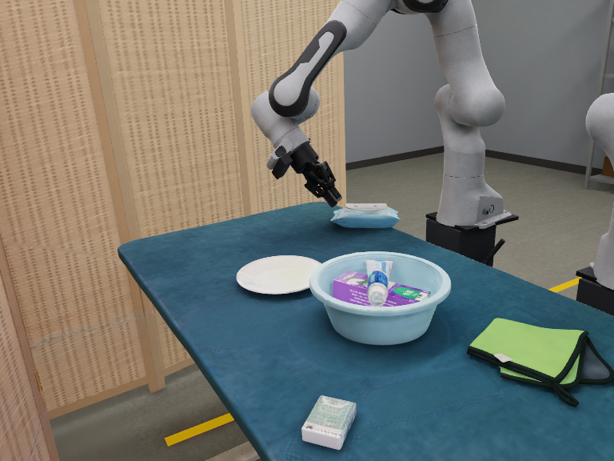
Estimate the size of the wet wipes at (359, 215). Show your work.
Real span ≈ 18.4 cm
Edges: (334, 215), (397, 215)
Apparent span = 397 - 334 = 63 px
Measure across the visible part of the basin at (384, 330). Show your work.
Real span ≈ 22.0 cm
Edges: (316, 298), (445, 298)
Apparent span = 445 - 316 = 129 px
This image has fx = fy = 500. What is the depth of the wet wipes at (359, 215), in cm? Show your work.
Distance from the camera = focal length × real span / apparent span = 500 × 18.4 / 63 = 146.0 cm
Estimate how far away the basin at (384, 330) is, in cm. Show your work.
Distance from the camera = focal length × real span / apparent span = 500 × 22.0 / 129 = 85.3 cm
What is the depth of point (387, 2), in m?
1.235
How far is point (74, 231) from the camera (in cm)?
167.7
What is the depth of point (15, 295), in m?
1.190
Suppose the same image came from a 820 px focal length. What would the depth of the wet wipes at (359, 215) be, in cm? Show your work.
Distance from the camera = focal length × real span / apparent span = 820 × 18.4 / 63 = 239.5 cm
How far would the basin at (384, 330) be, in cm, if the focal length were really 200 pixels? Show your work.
Distance from the camera = focal length × real span / apparent span = 200 × 22.0 / 129 = 34.1 cm
